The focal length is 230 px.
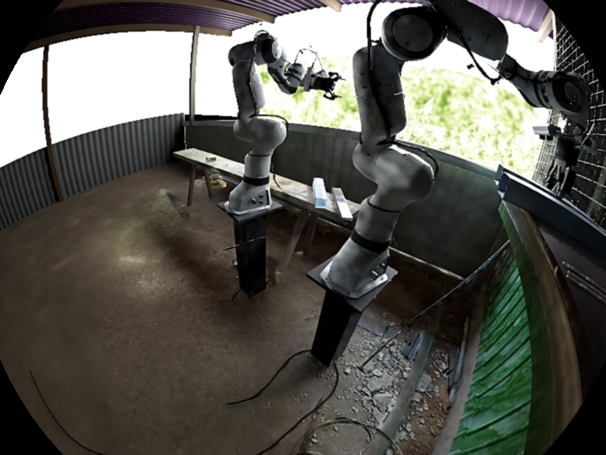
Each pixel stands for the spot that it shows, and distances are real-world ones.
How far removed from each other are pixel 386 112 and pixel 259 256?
2.997 feet

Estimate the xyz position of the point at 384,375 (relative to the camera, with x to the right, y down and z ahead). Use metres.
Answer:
(0.376, 0.682, 0.850)

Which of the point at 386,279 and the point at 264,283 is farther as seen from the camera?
the point at 264,283

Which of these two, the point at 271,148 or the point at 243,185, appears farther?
the point at 243,185

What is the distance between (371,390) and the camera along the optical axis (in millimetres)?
796

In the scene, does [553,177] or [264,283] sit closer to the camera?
[553,177]

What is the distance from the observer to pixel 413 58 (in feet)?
0.920

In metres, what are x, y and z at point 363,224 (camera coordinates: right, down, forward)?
(0.162, -0.007, 0.596)

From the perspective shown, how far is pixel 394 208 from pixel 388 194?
4.5 centimetres

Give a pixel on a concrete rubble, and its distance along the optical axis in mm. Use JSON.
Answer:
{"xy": [380, 383], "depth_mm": 815}

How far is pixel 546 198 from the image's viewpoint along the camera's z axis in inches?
10.72

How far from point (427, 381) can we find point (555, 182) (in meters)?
1.015

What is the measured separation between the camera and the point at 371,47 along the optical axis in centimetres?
30.5

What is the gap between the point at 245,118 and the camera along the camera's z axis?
0.801 metres

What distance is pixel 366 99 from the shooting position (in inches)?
15.84

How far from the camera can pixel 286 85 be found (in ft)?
3.210

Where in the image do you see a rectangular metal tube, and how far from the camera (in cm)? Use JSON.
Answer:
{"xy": [518, 193], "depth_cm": 31.5}

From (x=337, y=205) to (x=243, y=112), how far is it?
0.593m

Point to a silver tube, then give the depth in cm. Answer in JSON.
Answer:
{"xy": [338, 198], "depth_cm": 112.3}

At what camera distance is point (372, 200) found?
55.3 centimetres
